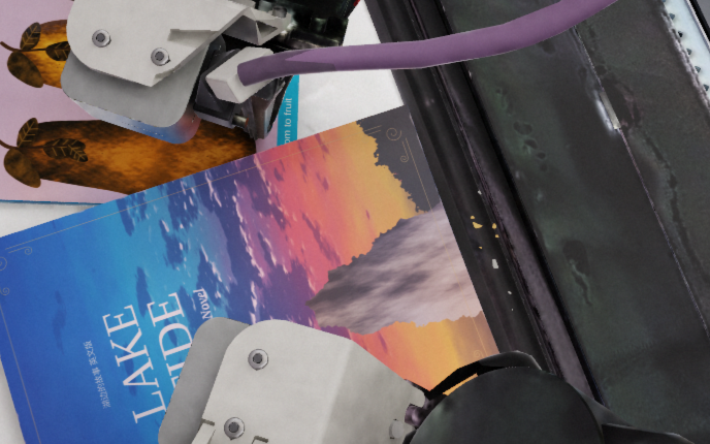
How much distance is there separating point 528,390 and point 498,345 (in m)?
0.277

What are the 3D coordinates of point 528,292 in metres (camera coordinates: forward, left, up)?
(0.496, -0.087, -0.035)

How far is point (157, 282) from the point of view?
1.454 ft

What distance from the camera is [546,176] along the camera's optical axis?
50.3 cm

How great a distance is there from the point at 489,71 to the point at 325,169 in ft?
0.382

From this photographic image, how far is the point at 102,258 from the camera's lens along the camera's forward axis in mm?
443

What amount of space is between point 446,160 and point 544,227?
2.45 inches

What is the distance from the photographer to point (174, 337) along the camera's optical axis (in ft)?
1.438

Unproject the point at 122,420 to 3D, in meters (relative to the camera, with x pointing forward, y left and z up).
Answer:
(0.427, 0.101, -0.086)

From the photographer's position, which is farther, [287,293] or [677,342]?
[677,342]

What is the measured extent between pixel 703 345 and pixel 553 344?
72 millimetres

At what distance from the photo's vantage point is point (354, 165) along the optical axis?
46.1cm

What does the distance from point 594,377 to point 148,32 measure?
0.904ft

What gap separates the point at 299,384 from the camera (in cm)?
26.8

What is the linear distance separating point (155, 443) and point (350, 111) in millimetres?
192

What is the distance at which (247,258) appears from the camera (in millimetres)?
449

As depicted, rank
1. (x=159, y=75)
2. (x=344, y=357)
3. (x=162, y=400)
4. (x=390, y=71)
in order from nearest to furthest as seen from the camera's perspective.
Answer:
(x=344, y=357)
(x=159, y=75)
(x=162, y=400)
(x=390, y=71)

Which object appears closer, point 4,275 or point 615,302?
point 4,275

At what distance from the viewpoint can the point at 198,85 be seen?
0.320 metres

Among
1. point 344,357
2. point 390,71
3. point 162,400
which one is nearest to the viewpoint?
point 344,357

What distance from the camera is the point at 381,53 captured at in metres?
0.272

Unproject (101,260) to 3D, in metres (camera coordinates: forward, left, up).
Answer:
(0.443, 0.113, -0.017)

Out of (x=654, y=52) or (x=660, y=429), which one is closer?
(x=660, y=429)
